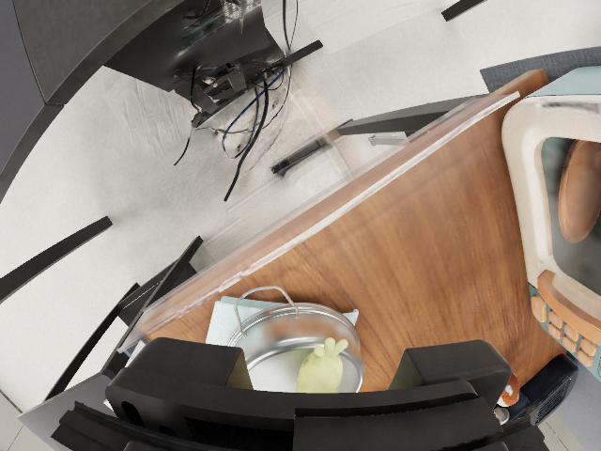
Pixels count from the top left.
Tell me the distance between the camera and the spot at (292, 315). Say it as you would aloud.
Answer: sixteen centimetres
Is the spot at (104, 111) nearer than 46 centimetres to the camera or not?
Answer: no
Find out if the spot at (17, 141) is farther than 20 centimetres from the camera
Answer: no
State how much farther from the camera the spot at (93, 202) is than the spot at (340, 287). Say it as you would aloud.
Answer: sixty-one centimetres
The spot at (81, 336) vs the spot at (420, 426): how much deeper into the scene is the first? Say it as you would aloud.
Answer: ninety-three centimetres
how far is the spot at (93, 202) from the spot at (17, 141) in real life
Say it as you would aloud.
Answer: ninety-two centimetres
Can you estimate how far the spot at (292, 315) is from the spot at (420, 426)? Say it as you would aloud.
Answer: fourteen centimetres
